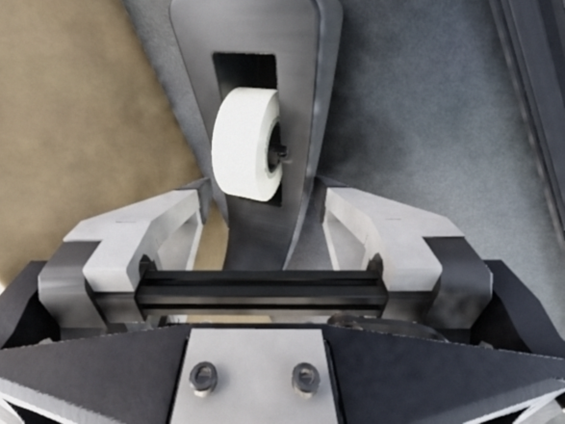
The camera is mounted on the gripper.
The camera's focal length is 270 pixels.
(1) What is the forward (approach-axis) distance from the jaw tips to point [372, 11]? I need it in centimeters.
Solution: 1.2 cm
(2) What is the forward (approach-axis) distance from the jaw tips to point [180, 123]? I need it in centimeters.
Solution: 4.7 cm
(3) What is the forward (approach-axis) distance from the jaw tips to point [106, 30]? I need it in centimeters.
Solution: 3.6 cm
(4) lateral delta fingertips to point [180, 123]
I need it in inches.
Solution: left 2.3 in
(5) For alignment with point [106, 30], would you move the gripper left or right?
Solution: left
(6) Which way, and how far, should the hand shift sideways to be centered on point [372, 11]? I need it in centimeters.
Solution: right 5.0 cm
